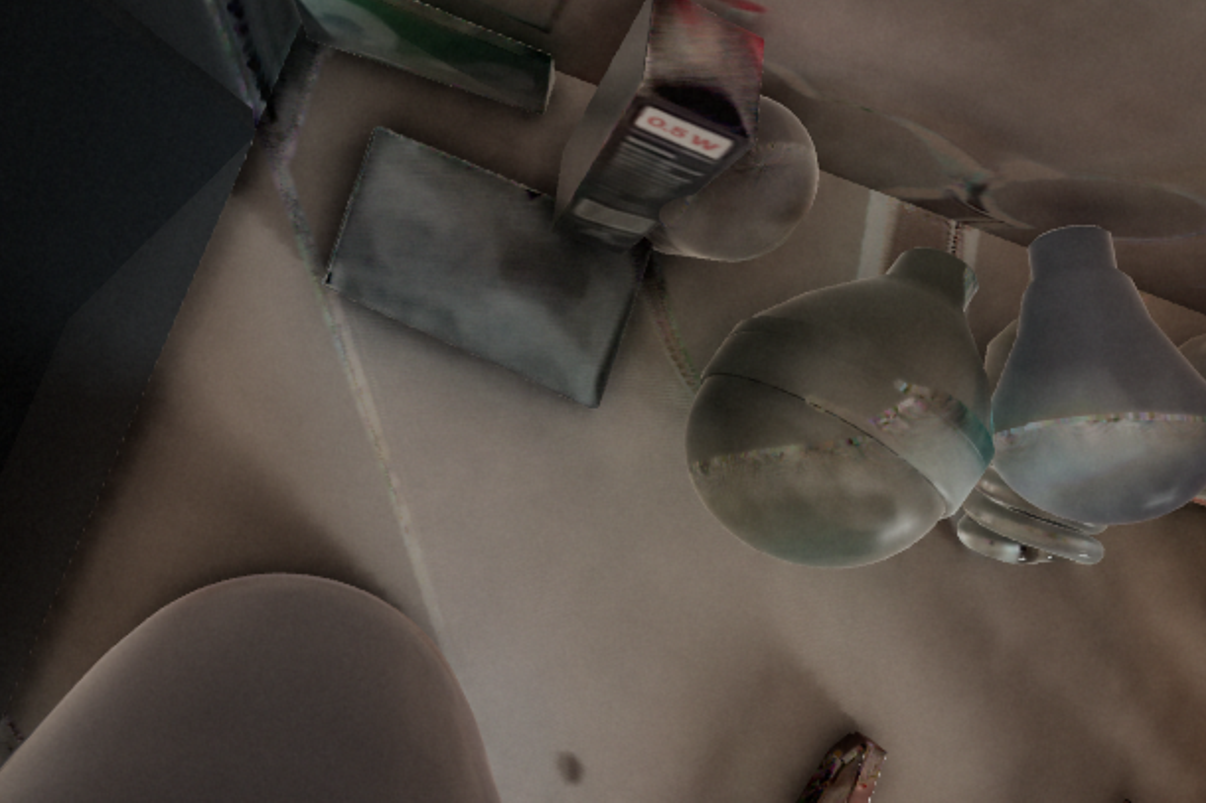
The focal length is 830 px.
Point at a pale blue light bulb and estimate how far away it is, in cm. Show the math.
Position in the image: (1072, 365)
Opposite edges: (1020, 302), (1161, 516)
Apparent size = √((1161 - 1020)² + (516 - 302)²) = 256 px
Actual size ≈ 7.3 cm
Depth = focal length × actual size / apparent size = 830 × 7.3 / 256 = 23.7 cm
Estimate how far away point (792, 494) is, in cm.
23.8
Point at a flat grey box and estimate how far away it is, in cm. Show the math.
Position in the image: (478, 259)
Opposite edges: (347, 204), (625, 326)
Apparent size = √((625 - 347)² + (326 - 204)²) = 304 px
Actual size ≈ 10.4 cm
Depth = focal length × actual size / apparent size = 830 × 10.4 / 304 = 28.4 cm
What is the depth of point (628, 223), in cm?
26.2
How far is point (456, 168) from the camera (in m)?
0.280
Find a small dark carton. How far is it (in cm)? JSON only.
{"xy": [703, 77], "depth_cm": 20.9}
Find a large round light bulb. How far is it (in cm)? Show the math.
Position in the image: (790, 460)
Opposite edges: (694, 488), (984, 367)
Apparent size = √((984 - 694)² + (488 - 367)²) = 314 px
Actual size ≈ 9.1 cm
Depth = focal length × actual size / apparent size = 830 × 9.1 / 314 = 24.1 cm
